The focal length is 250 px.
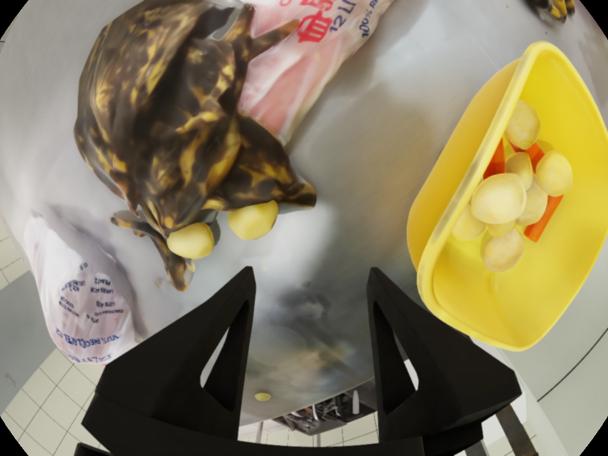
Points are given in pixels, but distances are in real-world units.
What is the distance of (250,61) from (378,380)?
0.630ft

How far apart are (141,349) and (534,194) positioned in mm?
289

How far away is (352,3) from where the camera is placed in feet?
0.36

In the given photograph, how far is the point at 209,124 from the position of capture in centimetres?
13.7

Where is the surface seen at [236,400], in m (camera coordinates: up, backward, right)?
(-0.067, -0.077, -0.026)

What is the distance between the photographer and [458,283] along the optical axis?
7.39 inches

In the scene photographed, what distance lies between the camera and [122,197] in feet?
0.62

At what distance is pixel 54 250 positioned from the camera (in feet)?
0.57

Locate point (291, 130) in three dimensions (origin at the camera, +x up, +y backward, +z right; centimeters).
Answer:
(7.3, -17.6, -1.0)

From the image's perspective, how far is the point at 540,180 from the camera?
0.480 ft

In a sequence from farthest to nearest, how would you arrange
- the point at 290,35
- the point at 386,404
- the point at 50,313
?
the point at 50,313
the point at 290,35
the point at 386,404

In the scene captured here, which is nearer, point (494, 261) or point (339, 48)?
point (339, 48)

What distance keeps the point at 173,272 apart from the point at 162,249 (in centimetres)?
3.3

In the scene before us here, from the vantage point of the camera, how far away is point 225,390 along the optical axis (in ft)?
0.26

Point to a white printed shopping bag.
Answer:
(99, 312)

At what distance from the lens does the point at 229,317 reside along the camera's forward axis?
77mm

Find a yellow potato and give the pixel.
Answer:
(503, 250)

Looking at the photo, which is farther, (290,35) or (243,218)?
(243,218)

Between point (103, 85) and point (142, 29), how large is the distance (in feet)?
0.20
